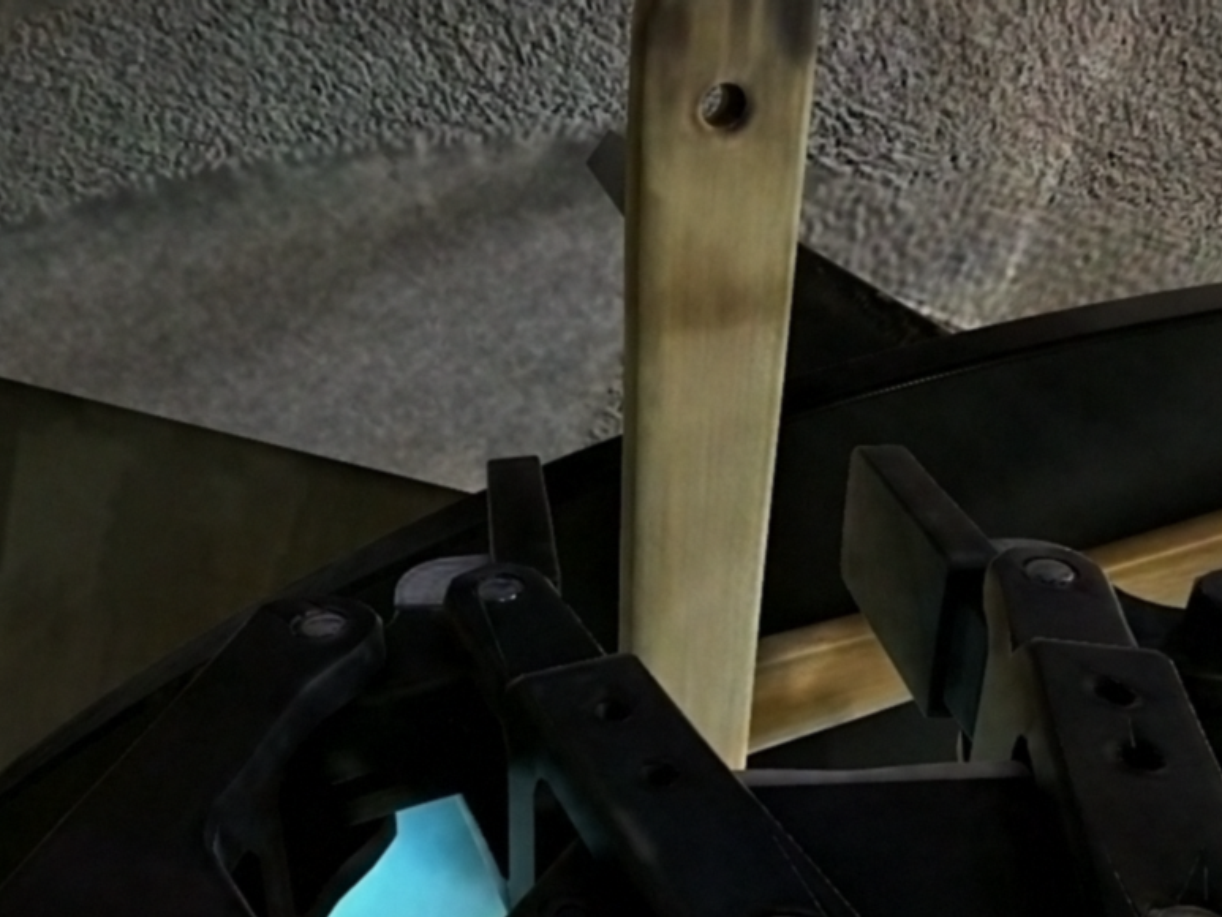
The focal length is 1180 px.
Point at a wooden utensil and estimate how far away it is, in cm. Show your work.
Location: (690, 446)
Endpoints: (623, 371), (782, 385)
Apparent size = √((782 - 623)² + (385 - 371)²) = 160 px
Real size ≈ 2.6 cm
Depth = focal length × real size / apparent size = 1180 × 2.6 / 160 = 19.2 cm
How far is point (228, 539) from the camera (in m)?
1.044
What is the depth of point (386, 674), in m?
0.121
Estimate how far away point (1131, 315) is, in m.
0.213
